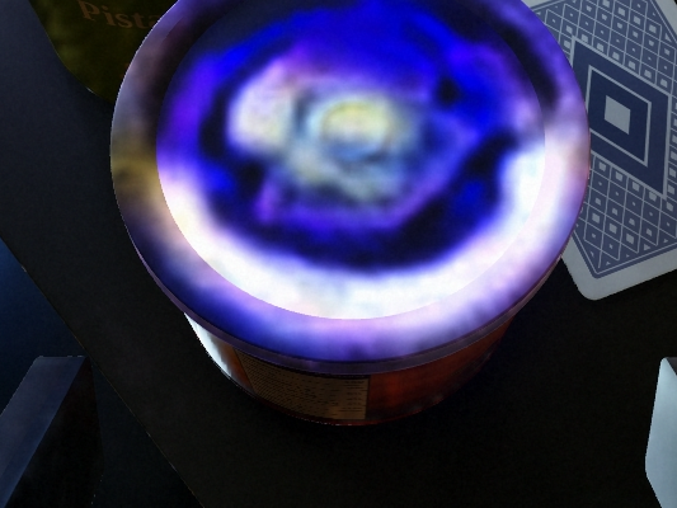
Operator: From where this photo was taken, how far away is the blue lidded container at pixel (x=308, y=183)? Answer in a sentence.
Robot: The camera is separated from the blue lidded container at pixel (x=308, y=183) by 15.7 cm.
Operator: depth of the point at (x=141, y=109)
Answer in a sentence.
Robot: The point at (x=141, y=109) sits 16.2 cm from the camera.
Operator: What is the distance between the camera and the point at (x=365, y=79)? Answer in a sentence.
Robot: The point at (x=365, y=79) appears at a camera distance of 16.4 cm.
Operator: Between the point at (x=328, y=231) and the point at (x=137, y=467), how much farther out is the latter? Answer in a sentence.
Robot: Relative to the camera, the point at (x=137, y=467) is deeper than the point at (x=328, y=231) by 33.1 cm.
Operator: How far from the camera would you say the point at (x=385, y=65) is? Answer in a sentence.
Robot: The point at (x=385, y=65) is at a depth of 16.5 cm.
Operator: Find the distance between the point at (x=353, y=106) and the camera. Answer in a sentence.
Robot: In camera coordinates, the point at (x=353, y=106) has a depth of 16.2 cm.
